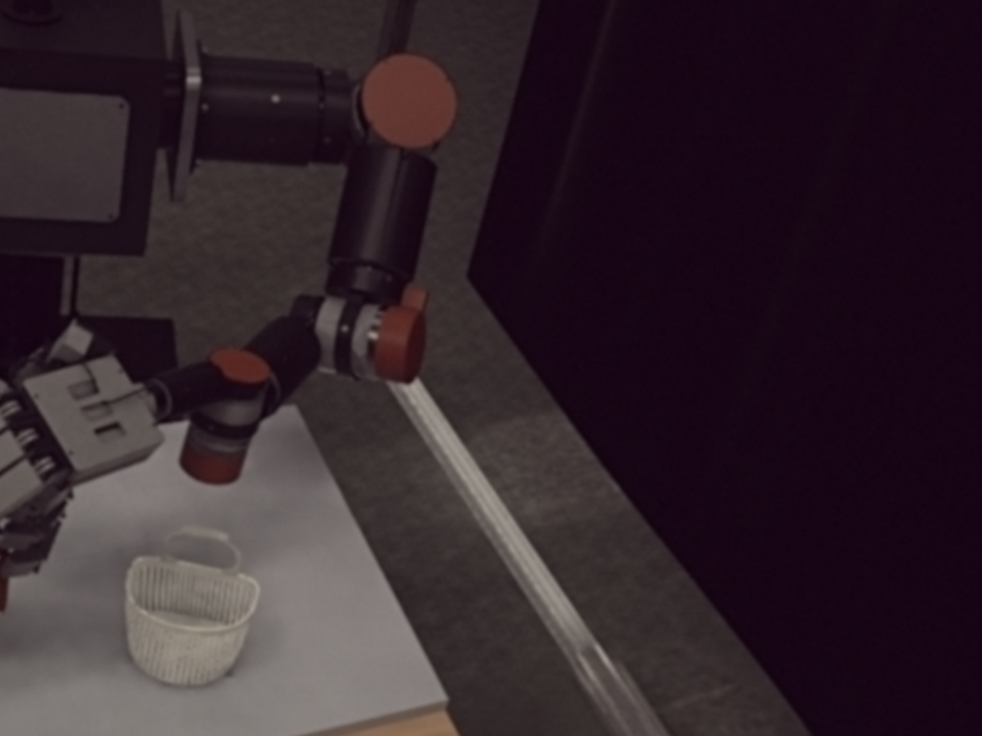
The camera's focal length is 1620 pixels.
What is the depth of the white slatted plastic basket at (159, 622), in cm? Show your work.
Real size: about 17.2 cm
Edges: (160, 680), (212, 528)
Apparent size = sqrt((212 - 160)^2 + (680 - 528)^2) = 161 px
Distance from the camera = focal length * real size / apparent size = 1620 * 17.2 / 161 = 173.1 cm
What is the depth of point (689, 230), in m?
2.774
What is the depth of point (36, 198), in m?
1.922
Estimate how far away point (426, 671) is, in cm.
180.8
